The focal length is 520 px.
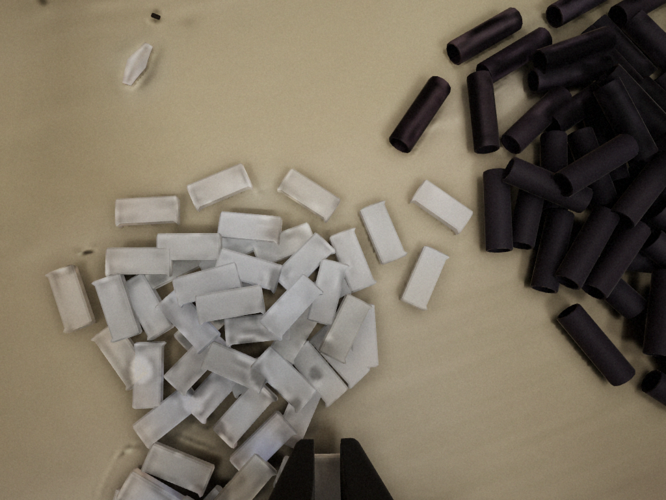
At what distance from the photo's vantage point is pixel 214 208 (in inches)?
5.17

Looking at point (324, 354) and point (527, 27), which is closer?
point (324, 354)

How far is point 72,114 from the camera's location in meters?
0.13

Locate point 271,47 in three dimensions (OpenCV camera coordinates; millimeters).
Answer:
(-16, -54, 140)

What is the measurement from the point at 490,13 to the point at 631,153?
0.06 meters

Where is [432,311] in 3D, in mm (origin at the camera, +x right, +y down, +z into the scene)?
(25, 15, 130)

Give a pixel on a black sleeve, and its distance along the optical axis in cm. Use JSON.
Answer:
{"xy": [596, 339], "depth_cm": 12.4}

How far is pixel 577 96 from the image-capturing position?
136 millimetres

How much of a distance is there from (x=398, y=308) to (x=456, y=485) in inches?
1.71

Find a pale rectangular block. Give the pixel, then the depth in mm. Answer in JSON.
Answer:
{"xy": [392, 248], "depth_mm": 129}

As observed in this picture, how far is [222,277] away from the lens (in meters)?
0.12

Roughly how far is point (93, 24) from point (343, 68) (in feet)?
0.22

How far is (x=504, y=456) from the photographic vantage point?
0.12 meters

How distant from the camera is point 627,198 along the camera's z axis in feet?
0.40

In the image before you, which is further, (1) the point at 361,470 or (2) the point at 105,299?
(2) the point at 105,299

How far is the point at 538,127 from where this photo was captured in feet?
0.44

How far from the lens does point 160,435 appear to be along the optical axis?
0.12m

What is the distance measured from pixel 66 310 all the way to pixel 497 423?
105mm
